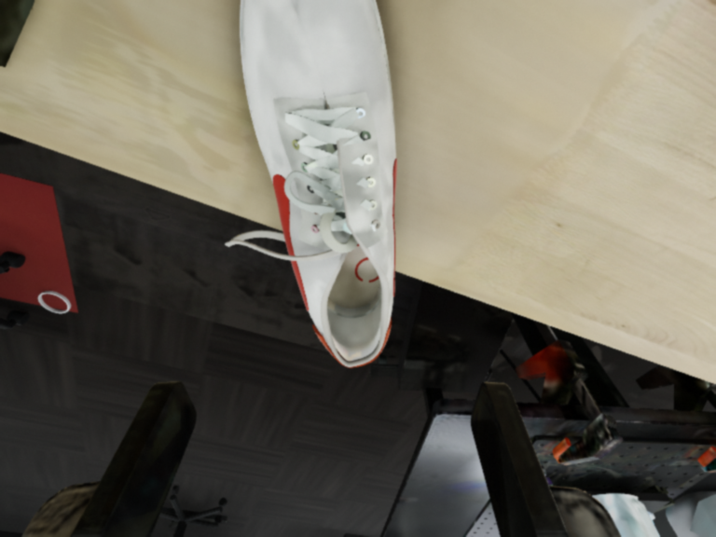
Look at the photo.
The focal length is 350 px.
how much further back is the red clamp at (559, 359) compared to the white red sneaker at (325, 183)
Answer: 32.6 centimeters
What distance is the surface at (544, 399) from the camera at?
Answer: 52.5 centimeters
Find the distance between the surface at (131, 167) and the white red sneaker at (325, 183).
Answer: 14.9 centimeters
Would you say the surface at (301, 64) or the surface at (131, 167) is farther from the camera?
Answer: the surface at (131, 167)
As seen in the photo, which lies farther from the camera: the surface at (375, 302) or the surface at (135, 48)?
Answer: the surface at (375, 302)
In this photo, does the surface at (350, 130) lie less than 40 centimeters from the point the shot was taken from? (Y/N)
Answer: Y
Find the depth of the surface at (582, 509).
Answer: 7.4 centimeters
